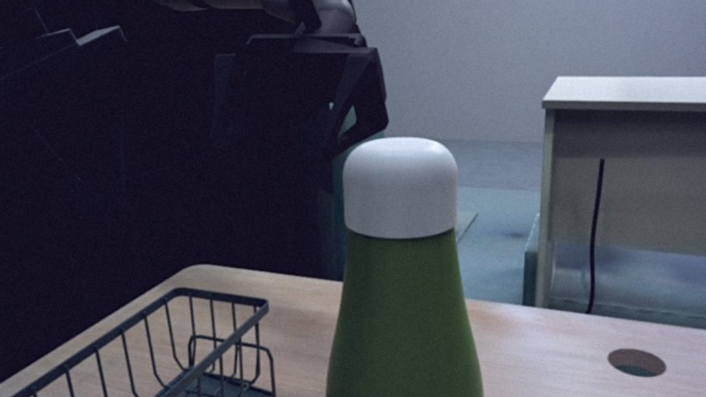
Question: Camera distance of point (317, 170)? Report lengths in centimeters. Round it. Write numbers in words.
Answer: one hundred ninety-two centimetres

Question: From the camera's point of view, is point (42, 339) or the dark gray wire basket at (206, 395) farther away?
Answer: point (42, 339)

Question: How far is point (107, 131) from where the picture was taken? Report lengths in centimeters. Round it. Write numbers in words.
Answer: twenty-five centimetres

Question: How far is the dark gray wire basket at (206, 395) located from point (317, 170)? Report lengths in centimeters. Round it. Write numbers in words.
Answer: one hundred forty-four centimetres

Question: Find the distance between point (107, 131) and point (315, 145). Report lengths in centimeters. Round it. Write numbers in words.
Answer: one hundred sixty-four centimetres

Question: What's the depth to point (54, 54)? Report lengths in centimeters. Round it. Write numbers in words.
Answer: twenty-two centimetres

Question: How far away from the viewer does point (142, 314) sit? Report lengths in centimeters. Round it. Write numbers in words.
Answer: forty-nine centimetres

